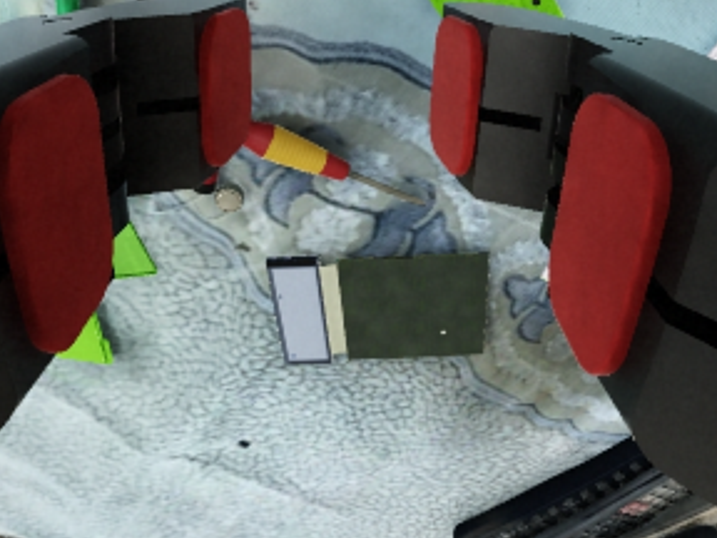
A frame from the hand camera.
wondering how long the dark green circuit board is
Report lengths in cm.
9.4 centimetres

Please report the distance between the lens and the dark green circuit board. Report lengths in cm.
27.5 centimetres

